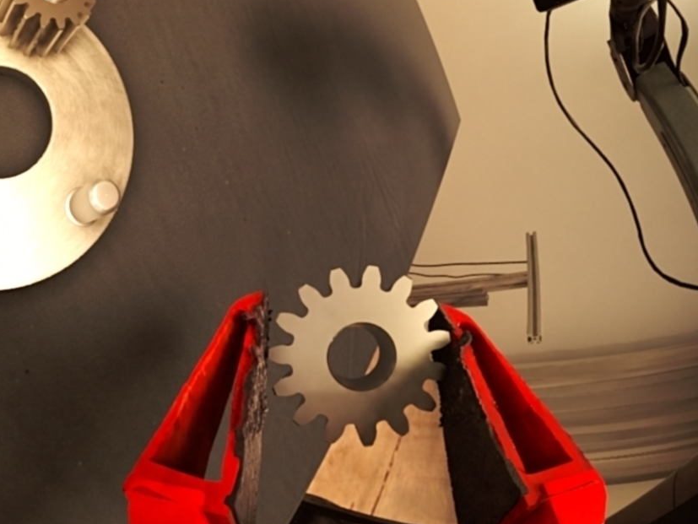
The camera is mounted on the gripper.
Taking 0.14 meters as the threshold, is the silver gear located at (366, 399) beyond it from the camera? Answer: no
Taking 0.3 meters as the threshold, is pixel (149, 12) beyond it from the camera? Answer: no
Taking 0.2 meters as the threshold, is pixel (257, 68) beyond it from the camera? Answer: yes
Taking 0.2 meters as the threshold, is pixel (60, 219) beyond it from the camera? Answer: no
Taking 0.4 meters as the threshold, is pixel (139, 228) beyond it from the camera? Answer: no
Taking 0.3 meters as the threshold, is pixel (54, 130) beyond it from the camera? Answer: no
